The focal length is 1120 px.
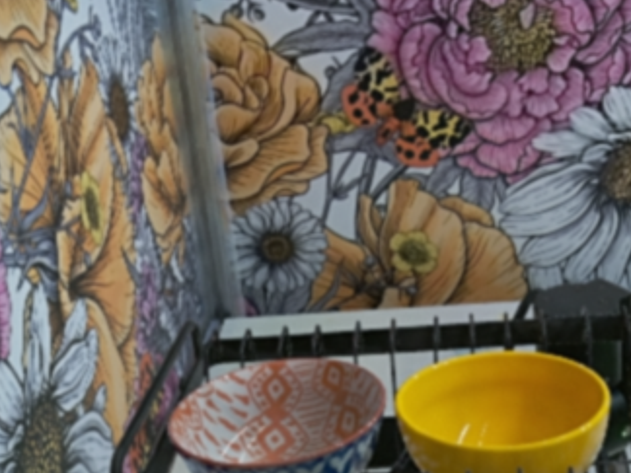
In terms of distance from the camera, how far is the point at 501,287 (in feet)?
4.48

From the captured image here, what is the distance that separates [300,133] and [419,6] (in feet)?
0.65

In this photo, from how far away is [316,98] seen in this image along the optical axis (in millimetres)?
1302

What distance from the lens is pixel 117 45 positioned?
1105 mm

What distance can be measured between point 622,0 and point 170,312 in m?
0.60

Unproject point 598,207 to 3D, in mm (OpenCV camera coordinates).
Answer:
(337, -35, 1315)

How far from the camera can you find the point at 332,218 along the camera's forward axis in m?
1.35

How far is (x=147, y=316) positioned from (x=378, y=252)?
0.35 m

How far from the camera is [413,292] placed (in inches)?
54.29

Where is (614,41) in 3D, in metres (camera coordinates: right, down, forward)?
(0.334, -0.217, 1.247)

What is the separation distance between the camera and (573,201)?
4.317 feet

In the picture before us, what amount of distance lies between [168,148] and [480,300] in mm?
421

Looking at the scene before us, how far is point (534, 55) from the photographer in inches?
49.61

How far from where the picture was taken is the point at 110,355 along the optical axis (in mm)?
993

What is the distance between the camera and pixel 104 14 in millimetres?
1072

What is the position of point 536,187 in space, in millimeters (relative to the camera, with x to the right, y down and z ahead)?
(262, -57, 1314)
